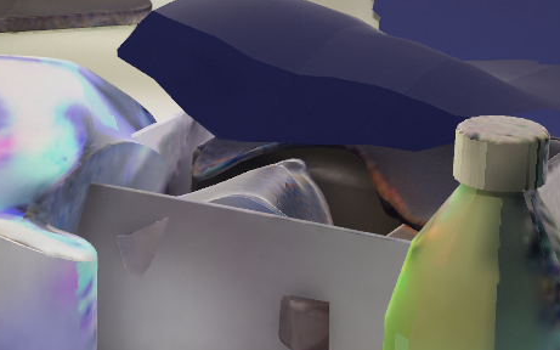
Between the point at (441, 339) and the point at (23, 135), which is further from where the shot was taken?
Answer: point at (23, 135)
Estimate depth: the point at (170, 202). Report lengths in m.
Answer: 1.38
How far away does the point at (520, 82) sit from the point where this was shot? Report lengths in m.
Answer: 1.56
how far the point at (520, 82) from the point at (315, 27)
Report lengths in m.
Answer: 0.11
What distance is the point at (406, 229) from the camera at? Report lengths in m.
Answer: 1.41
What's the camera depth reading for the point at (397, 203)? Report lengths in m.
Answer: 1.43
